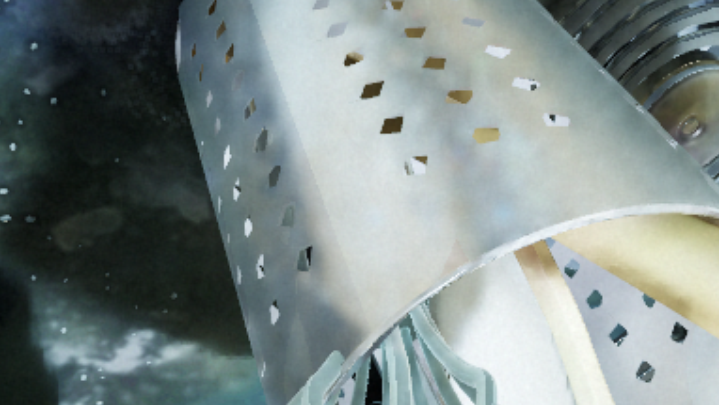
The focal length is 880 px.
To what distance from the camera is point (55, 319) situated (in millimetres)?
367

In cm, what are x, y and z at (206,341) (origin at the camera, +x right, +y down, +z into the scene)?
(-7.0, 6.3, 40.3)

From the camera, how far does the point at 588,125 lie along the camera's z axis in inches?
7.15

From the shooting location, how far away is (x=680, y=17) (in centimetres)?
36.6

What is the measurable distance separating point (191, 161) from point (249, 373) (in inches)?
5.11

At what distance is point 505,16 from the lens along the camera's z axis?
220 mm

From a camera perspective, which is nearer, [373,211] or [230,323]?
[373,211]

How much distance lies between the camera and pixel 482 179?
0.168 meters

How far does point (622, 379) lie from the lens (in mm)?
255

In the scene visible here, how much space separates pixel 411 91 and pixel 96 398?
0.271m

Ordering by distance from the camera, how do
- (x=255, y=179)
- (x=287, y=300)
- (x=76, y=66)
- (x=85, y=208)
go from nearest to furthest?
(x=287, y=300), (x=255, y=179), (x=76, y=66), (x=85, y=208)

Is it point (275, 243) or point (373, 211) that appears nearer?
point (373, 211)

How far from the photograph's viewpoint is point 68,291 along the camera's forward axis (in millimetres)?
360

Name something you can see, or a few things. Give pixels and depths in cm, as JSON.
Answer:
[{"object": "steel utensil holder", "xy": [548, 187], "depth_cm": 16.4}]

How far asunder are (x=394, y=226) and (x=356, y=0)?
0.081 metres

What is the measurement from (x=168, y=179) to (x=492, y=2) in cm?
16.6

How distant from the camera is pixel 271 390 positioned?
0.191 metres

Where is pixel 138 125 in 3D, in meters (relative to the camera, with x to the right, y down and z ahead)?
(-0.081, -0.028, 0.325)
